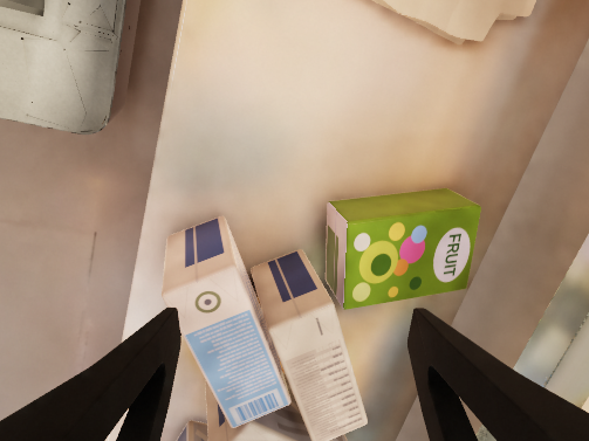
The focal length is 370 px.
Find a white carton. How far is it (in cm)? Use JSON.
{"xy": [285, 295], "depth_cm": 22.1}
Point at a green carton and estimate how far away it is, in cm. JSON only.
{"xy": [406, 229], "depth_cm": 23.1}
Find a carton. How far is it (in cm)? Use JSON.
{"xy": [210, 282], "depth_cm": 18.3}
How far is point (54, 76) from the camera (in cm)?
66.2
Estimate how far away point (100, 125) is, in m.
0.71
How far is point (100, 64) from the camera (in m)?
0.67
